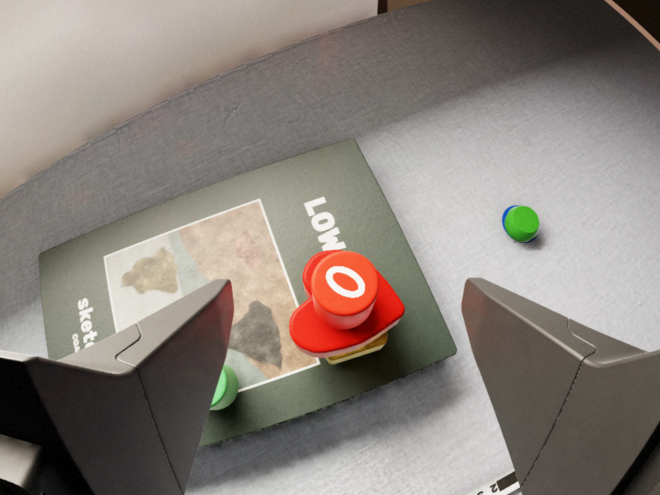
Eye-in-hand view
**Question:** Which is nearest the camera out of the red cylinder seen at (x=335, y=274) and the point at (x=292, y=127)?
**Answer:** The red cylinder seen at (x=335, y=274)

**Question:** What's the depth of the point at (x=614, y=206) in this frame in centimetres?
**Answer:** Roughly 30.1 cm

**Question:** I'd like the distance from the camera to the green toy seen at (x=523, y=223). Use centimetres.
**Answer:** Roughly 27.6 cm

